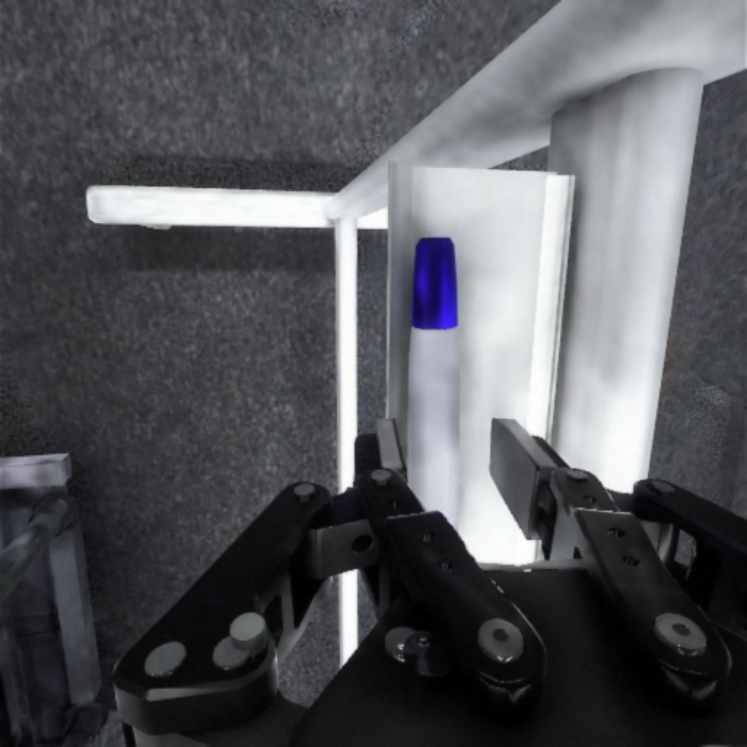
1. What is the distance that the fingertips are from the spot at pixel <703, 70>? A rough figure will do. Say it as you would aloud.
five inches
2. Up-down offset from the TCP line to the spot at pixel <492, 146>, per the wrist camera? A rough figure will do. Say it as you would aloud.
up four inches
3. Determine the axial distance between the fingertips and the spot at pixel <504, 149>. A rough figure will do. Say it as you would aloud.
five inches
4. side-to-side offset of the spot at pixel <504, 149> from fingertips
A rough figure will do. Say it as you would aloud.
right two inches
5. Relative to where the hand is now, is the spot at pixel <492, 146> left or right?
right
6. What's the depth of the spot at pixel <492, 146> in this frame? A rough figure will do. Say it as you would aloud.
ten inches
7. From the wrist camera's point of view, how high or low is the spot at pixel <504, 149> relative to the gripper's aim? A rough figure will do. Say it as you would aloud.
up four inches
